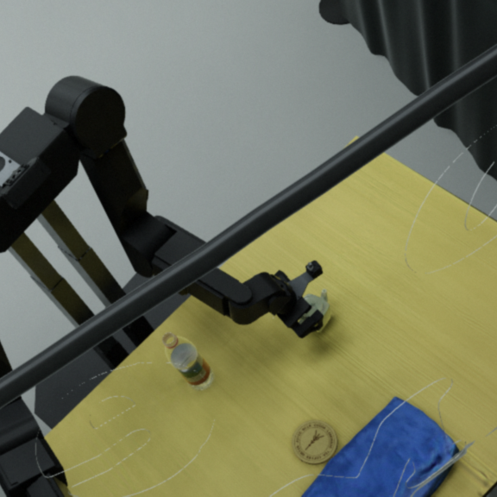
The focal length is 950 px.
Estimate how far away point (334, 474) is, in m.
1.893
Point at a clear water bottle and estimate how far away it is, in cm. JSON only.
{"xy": [193, 360], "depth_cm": 201.5}
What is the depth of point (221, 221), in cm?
324.2
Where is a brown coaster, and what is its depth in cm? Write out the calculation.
Location: (310, 434)
Edges: (298, 458), (330, 426)
Span in the image = √((330 - 298)² + (458 - 426)²) = 45 px
Actual span ≈ 9.5 cm
Distance from the camera = focal length · actual span / span in the image = 950 · 9.5 / 45 = 200.6 cm
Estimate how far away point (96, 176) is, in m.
1.876
